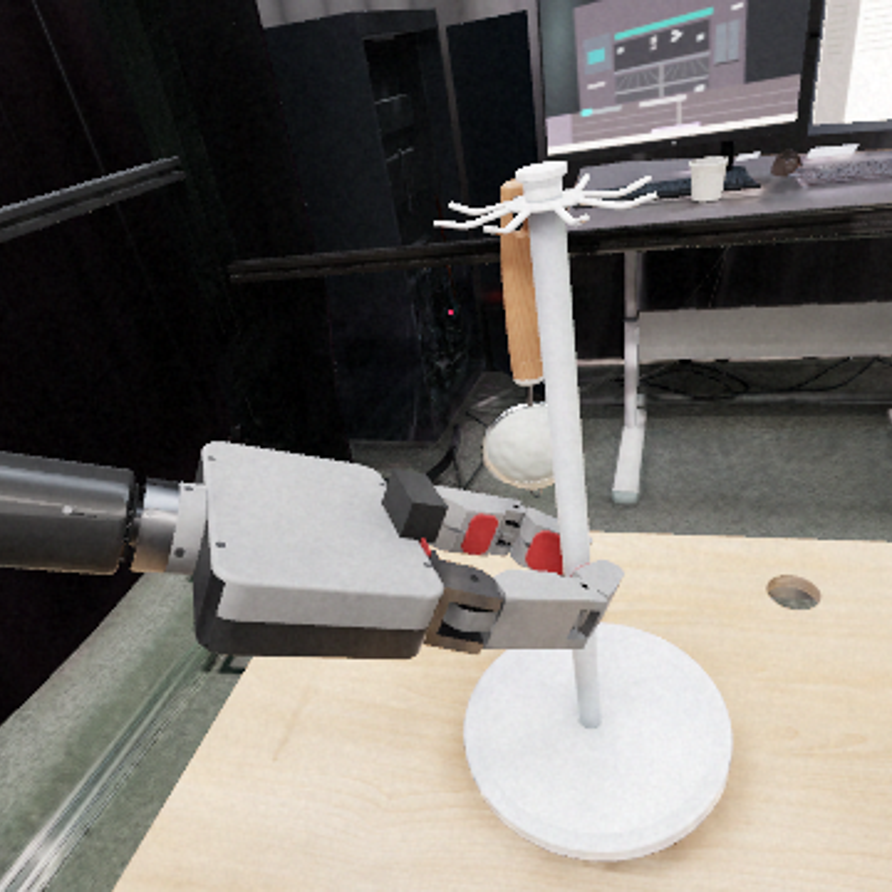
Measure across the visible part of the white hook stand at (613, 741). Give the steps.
Actual size ≈ 20.3 cm
Edge pixels: (473, 782), (725, 709)
Size in the image = sqrt((725 - 473)^2 + (782 - 709)^2) = 262 px
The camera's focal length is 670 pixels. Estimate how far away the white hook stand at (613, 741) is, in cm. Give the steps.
Distance from the camera = focal length * actual size / size in the image = 670 * 20.3 / 262 = 51.9 cm
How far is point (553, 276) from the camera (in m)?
0.348
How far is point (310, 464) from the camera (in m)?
0.419
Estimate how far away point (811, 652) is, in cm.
62.1
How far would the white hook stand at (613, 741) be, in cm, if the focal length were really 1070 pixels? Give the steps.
Distance from the camera = focal length * actual size / size in the image = 1070 * 20.3 / 262 = 82.9 cm
